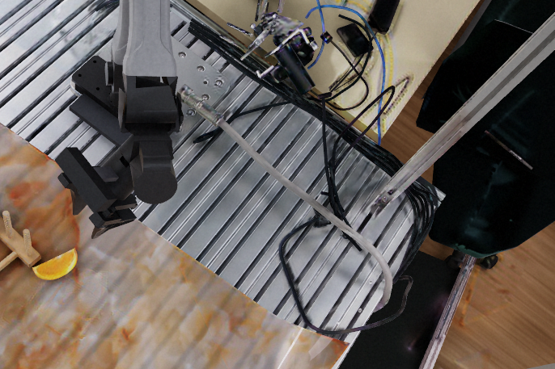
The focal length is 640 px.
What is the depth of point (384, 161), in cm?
126.5
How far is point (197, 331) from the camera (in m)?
1.054
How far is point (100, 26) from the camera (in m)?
1.229
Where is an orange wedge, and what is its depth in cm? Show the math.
Position in the image: (50, 267)
Edges: (37, 276), (77, 258)
Span in the image = sqrt((77 - 37)**2 + (276 - 258)**2) = 44 px
Physical span ~ 6.8 cm
Depth = focal length * physical span / span in the image = 640 * 6.8 / 44 = 98.9 cm
